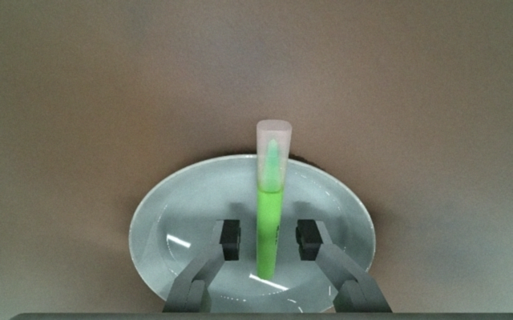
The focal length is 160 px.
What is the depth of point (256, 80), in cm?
9.5
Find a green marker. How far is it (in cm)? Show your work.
Location: (267, 252)
Edge pixels: (256, 234), (277, 235)
Apparent size = √((277 − 256)² + (235 − 234)²) = 21 px
Actual size ≈ 1.4 cm
Distance from the camera = focal length × actual size / apparent size = 160 × 1.4 / 21 = 10.7 cm
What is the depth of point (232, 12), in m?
0.083
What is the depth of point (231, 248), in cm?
8.7
